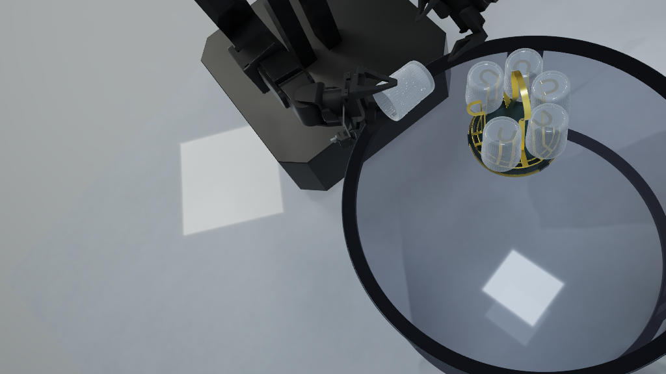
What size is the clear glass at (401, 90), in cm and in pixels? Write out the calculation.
True span ≈ 11.9 cm
Endpoints: (381, 109), (427, 69)
Span in the image = √((427 - 381)² + (109 - 69)²) = 61 px
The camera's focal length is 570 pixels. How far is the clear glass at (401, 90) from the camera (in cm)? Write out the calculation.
Depth = focal length · true span / span in the image = 570 · 11.9 / 61 = 111.2 cm
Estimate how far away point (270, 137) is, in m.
1.66
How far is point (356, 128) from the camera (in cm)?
113.1
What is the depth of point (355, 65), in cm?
167.8
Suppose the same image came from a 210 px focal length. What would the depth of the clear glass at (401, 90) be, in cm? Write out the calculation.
Depth = focal length · true span / span in the image = 210 · 11.9 / 61 = 41.0 cm
